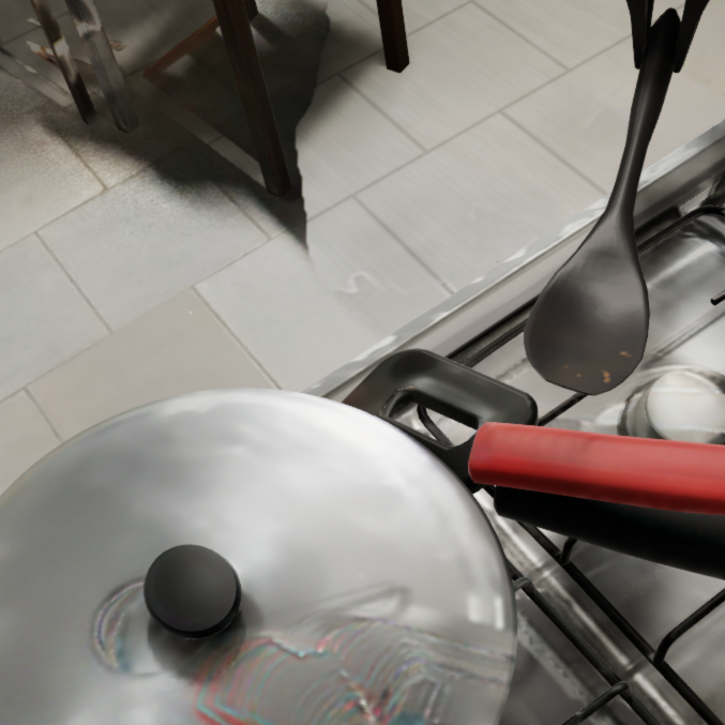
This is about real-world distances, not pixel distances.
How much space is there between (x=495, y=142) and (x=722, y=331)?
146.6 cm

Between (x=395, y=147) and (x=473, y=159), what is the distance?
154 mm

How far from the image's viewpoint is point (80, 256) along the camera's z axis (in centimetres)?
201.2

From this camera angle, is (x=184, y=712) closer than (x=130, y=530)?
Yes

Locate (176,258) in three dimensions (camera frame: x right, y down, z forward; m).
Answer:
(-0.337, -0.188, 1.973)

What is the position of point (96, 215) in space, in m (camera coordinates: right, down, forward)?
(-0.505, -0.279, 2.072)

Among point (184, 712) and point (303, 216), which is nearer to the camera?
point (184, 712)

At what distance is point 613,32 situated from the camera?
7.148ft

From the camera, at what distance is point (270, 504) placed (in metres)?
0.425

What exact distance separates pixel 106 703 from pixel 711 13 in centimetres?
211.1

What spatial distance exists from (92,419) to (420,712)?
4.869 feet

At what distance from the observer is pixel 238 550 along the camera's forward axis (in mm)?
411

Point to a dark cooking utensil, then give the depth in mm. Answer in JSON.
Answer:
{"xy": [593, 328], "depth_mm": 511}

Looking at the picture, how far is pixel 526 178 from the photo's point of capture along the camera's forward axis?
77.52 inches

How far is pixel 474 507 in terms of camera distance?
0.418m

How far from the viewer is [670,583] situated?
53.6 centimetres

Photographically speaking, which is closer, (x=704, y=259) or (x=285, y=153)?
(x=704, y=259)

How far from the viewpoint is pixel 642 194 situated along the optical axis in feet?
2.233
